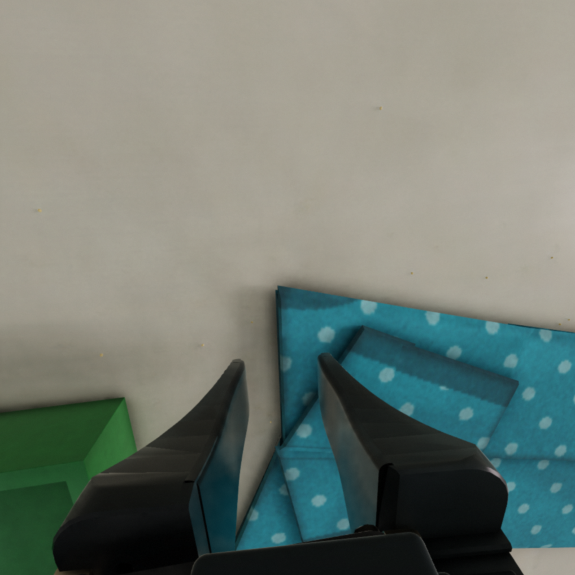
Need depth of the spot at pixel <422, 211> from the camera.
14.4 cm
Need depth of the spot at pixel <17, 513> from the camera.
15.1 cm
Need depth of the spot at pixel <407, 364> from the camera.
14.9 cm
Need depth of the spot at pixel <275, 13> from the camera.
11.6 cm
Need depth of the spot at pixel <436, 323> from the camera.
15.1 cm
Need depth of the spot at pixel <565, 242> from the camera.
15.9 cm
